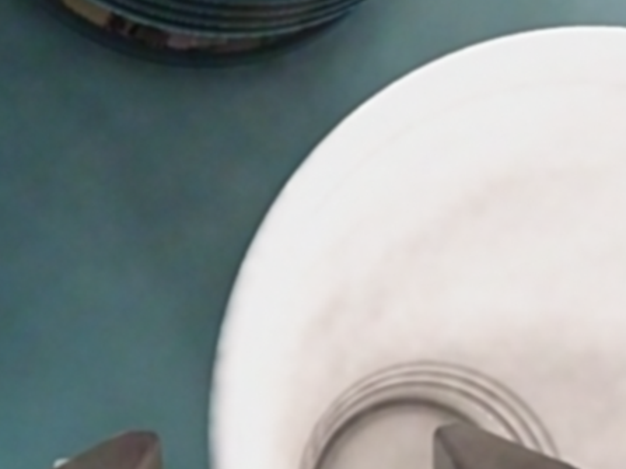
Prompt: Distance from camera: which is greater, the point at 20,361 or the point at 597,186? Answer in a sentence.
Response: Between the point at 20,361 and the point at 597,186, the one lying at greater depth is the point at 20,361.

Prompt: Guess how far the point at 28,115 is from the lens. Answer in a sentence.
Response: The distance from the camera to the point at 28,115 is 23.5 cm.

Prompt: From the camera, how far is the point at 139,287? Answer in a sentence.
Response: Looking through the camera, the point at 139,287 is about 23.3 cm away.

